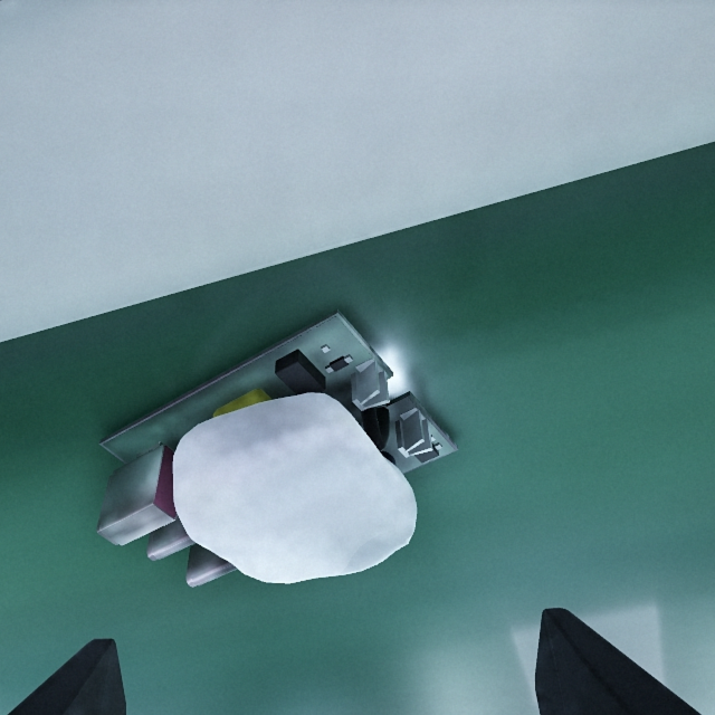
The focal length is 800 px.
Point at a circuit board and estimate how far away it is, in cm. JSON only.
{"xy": [298, 410], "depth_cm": 11.6}
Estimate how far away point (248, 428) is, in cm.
11.8
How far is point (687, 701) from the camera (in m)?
0.210
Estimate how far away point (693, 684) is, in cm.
20.4
